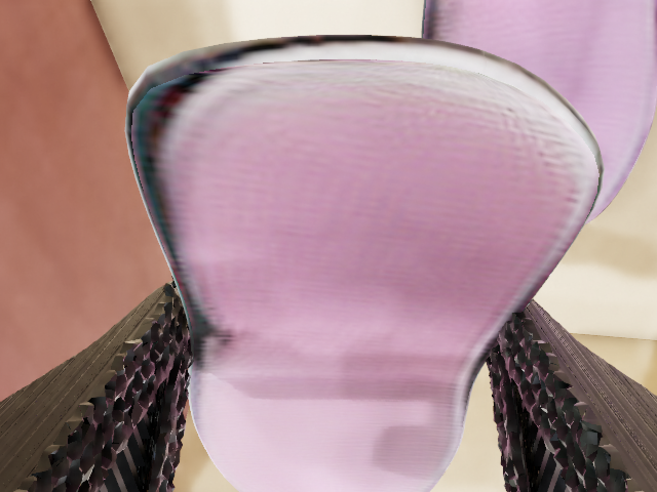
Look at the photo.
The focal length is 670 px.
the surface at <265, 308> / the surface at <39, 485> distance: 2 in.
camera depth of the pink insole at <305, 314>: 5 in.
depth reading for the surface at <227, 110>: 3 in.
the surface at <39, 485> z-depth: 3 in.
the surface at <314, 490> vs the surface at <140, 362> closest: The surface at <140, 362>.
